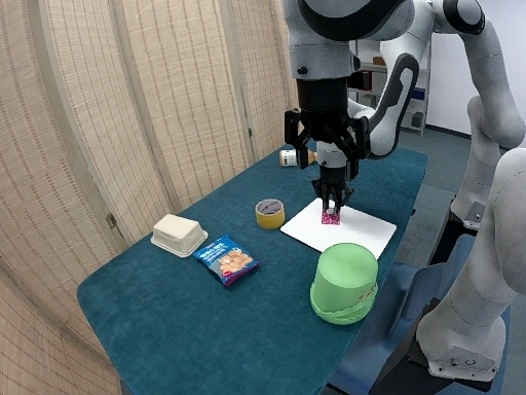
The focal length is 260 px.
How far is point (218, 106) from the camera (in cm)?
111.3
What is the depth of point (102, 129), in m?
0.708
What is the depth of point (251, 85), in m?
1.180
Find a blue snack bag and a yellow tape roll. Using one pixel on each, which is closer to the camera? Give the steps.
Blue snack bag: pixel (228, 261), depth: about 63.2 cm
Yellow tape roll: pixel (273, 208), depth: about 82.0 cm
Depths: 63.2 < 82.0
Answer: blue snack bag
